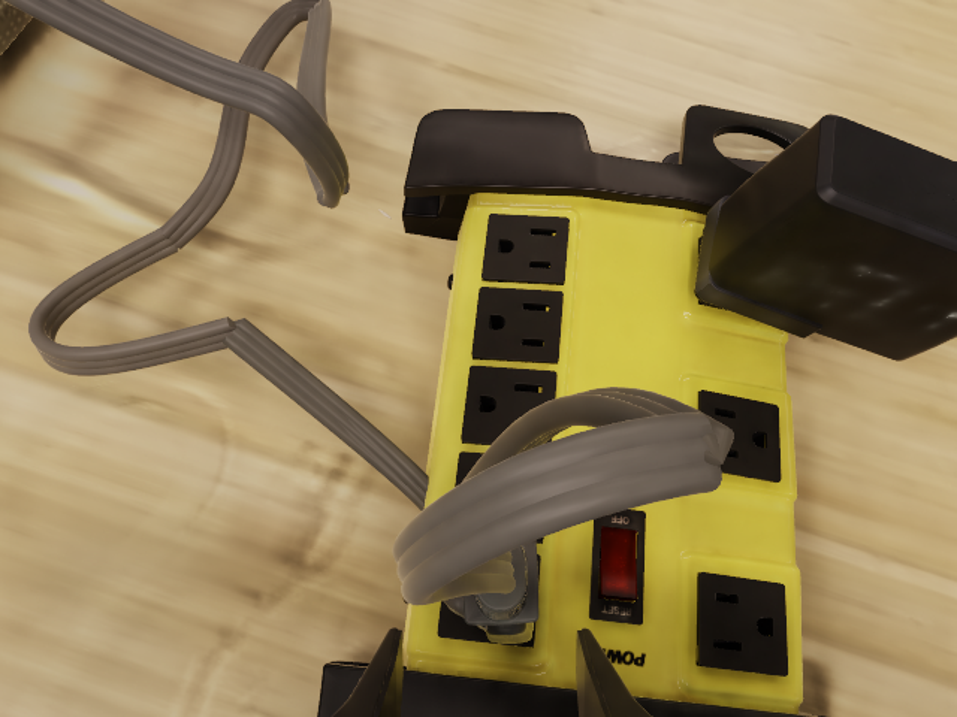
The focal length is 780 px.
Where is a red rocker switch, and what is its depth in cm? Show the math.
Pixel: (616, 559)
Endpoints: (618, 528), (618, 600)
Size in the image = 600 - 528 = 72 px
Physical size ≈ 2.1 cm
Depth = focal length × physical size / size in the image = 780 × 2.1 / 72 = 22.8 cm
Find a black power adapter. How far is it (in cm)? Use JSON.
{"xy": [796, 247], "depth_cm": 21.8}
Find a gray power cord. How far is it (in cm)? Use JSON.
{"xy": [510, 508], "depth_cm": 8.9}
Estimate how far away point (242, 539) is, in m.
0.27
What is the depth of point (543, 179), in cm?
27.3
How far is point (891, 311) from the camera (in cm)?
23.6
